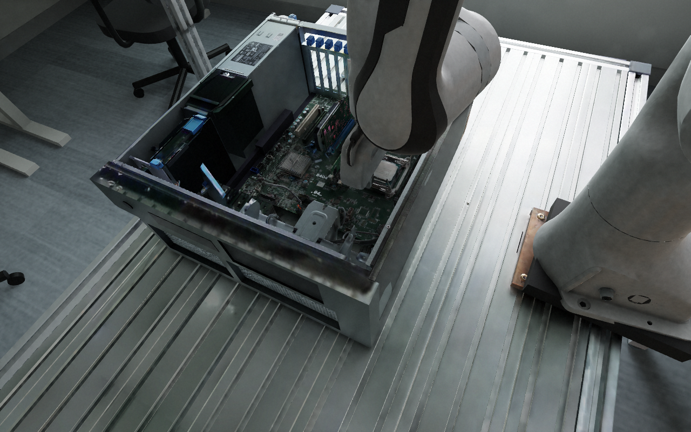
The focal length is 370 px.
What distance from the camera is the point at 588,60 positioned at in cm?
85.2

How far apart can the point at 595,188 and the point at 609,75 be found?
0.558 m

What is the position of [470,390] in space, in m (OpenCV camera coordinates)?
(0.164, 0.229, 0.488)

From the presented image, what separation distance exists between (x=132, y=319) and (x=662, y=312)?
0.749 m

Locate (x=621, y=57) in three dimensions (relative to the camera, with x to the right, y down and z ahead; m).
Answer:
(1.406, -0.807, 1.888)

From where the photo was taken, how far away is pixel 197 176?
597 millimetres

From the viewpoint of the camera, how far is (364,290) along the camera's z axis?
394mm

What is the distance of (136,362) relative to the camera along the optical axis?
53.8 centimetres

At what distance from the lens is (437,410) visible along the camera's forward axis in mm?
478

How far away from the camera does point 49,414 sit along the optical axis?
50.7 cm

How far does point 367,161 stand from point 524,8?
193.2cm

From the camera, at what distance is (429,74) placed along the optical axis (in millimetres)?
303

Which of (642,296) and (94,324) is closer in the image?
(642,296)

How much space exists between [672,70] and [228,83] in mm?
575

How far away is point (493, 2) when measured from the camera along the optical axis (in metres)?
1.943

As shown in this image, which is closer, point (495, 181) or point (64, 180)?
point (495, 181)

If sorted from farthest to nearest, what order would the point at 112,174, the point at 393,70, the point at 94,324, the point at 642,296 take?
the point at 94,324
the point at 112,174
the point at 642,296
the point at 393,70
